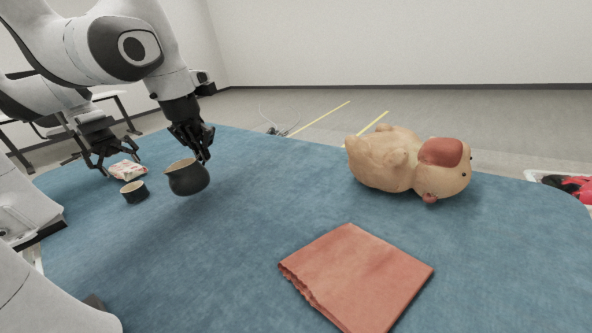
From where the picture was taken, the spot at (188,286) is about 36 cm away.
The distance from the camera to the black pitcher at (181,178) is 49 cm.
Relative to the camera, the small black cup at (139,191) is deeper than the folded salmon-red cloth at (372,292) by 29 cm.
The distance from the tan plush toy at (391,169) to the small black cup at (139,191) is 63 cm.
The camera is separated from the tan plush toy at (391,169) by 43 cm.
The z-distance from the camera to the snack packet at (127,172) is 73 cm.
